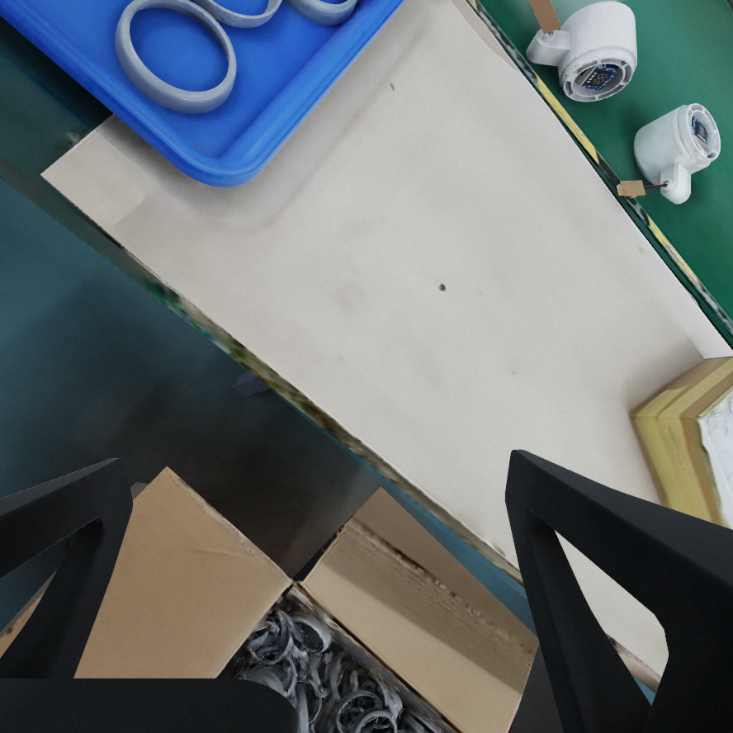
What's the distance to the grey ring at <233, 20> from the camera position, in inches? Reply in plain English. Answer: Roughly 11.7 inches from the viewpoint.
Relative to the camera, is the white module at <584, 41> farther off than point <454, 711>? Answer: Nope
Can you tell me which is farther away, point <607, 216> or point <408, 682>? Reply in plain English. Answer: Point <408, 682> is more distant.
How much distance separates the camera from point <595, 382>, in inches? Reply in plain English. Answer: Roughly 16.8 inches.
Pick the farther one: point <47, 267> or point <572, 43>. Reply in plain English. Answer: Point <47, 267> sits farther back.
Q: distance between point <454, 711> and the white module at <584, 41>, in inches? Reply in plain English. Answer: Around 27.1 inches, point to point.
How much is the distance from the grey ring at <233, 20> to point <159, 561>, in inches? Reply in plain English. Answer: approx 17.0 inches
